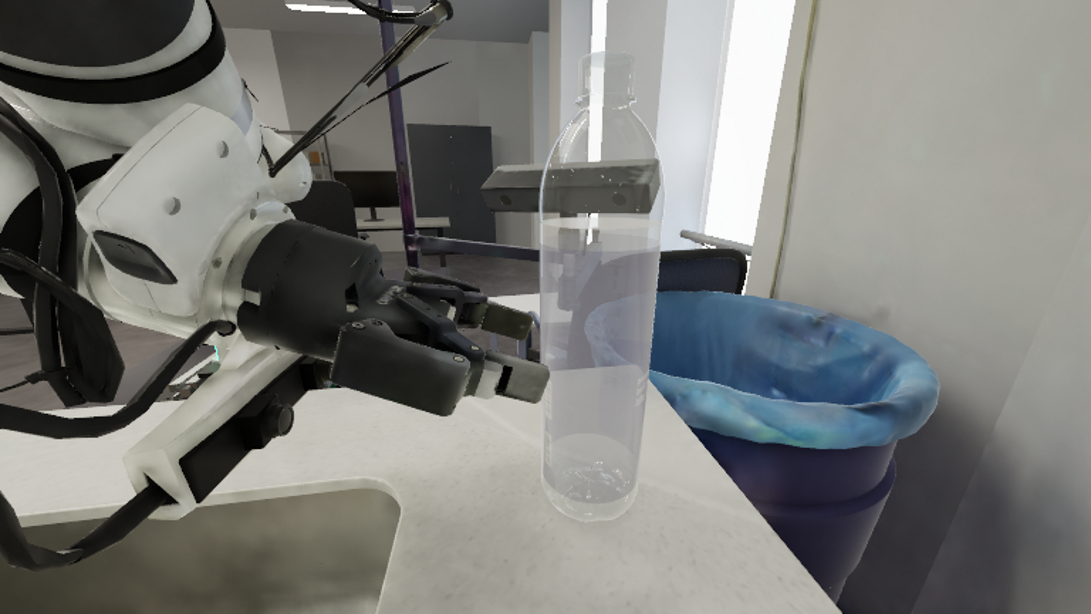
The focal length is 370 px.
How long is the clear bottle at column 618, row 272 please? Roughly is fine. about 0.26 metres
Give your best guess for how wide the clear bottle at column 618, row 272 is. Roughly is fine. about 0.07 metres
camera to the clear bottle at column 618, row 272 distance pls
Roughly is fine. about 0.19 metres
